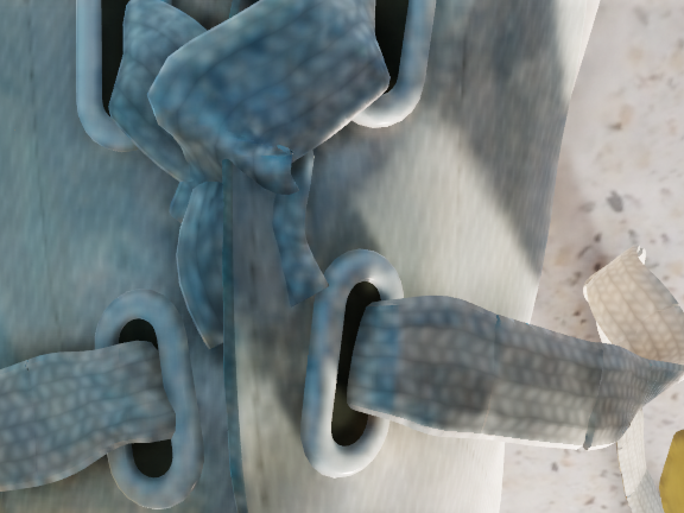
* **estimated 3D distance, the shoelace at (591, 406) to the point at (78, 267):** 5.5 centimeters
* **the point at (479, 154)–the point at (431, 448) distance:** 3.1 centimeters
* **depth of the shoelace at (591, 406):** 6.8 centimeters
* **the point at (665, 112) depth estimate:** 13.0 centimeters
